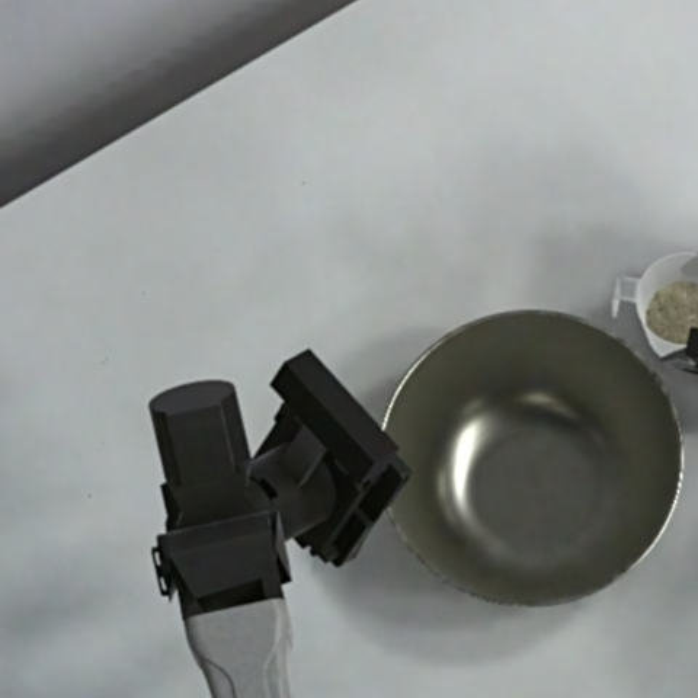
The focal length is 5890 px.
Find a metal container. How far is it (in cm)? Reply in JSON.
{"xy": [591, 441], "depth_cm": 421.8}
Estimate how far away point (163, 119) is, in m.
4.287
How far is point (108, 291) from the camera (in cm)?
425.0
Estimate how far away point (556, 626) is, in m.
4.182
